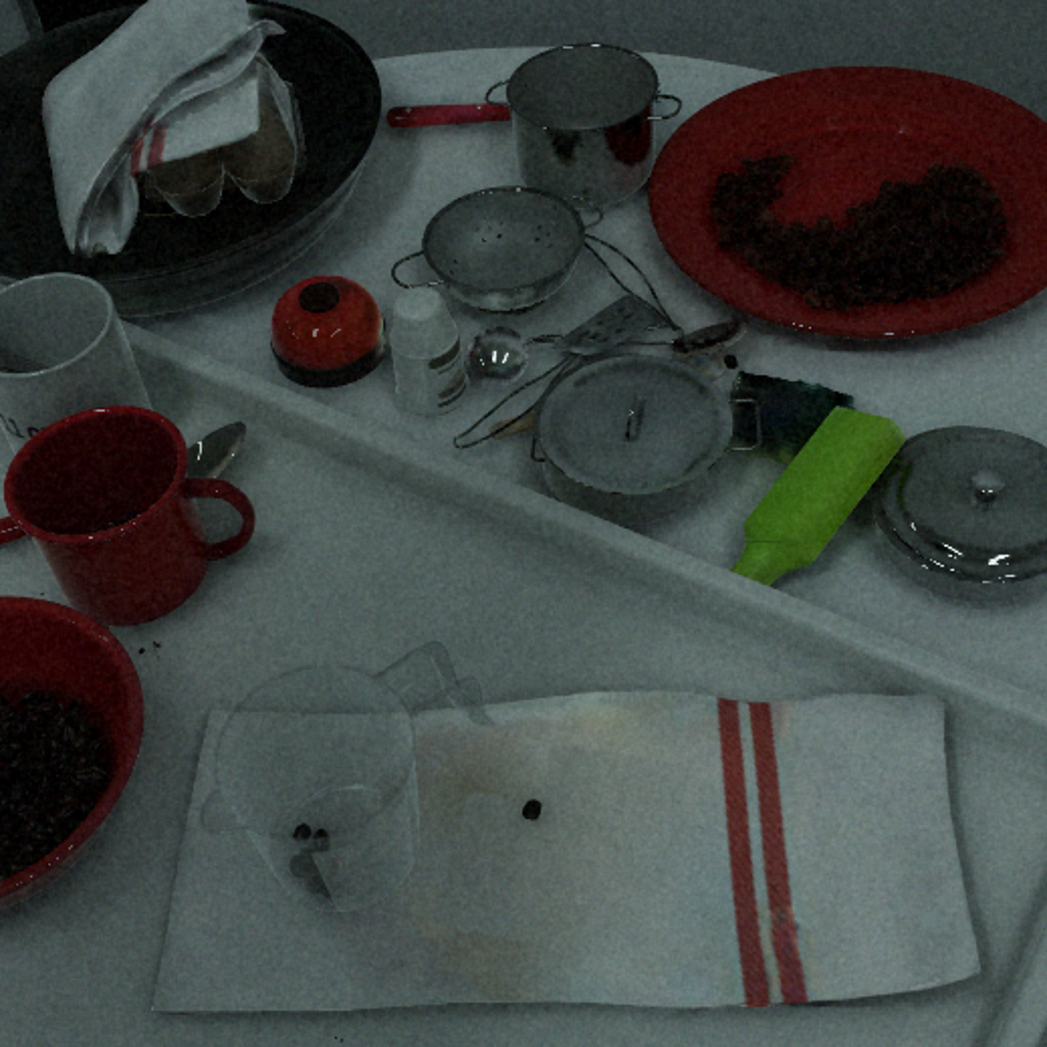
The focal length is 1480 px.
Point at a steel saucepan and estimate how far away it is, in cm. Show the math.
Pixel: (569, 138)
Opposite edges: (518, 172), (655, 70)
Size in pixels = sqrt((655 - 518)^2 + (172 - 70)^2) = 171 px
Physical size ≈ 10.6 cm
Depth = focal length * physical size / size in pixels = 1480 * 10.6 / 171 = 91.7 cm
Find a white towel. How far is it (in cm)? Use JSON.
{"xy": [180, 63], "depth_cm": 92.5}
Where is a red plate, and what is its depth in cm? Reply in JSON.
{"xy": [926, 109], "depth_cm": 95.5}
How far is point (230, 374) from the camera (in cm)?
83.9
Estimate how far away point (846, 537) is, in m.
0.75
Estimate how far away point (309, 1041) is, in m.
0.60
